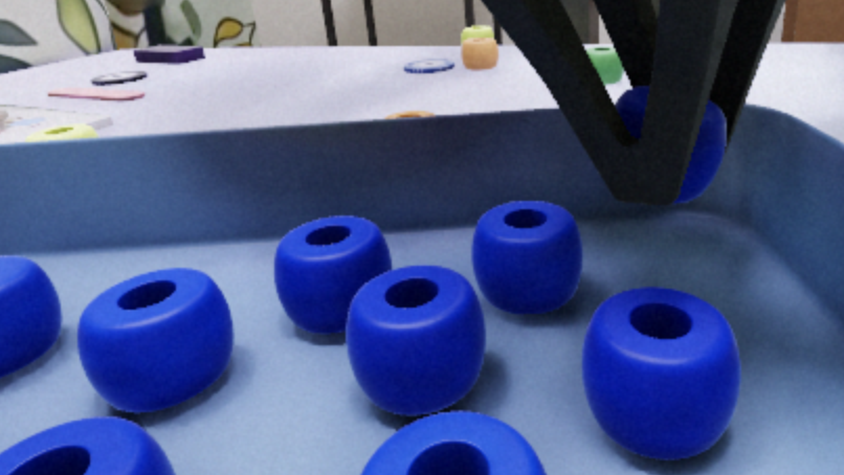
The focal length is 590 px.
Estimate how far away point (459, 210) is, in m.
0.19
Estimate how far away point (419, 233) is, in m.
0.19
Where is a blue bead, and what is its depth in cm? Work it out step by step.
Location: (187, 344)
Edges: (132, 278), (181, 401)
Apparent span = √((181 − 132)² + (401 − 278)²) = 132 px
Actual span ≈ 2.9 cm
Distance = focal length × actual span / apparent span = 590 × 2.9 / 132 = 13.0 cm
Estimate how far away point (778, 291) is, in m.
0.15
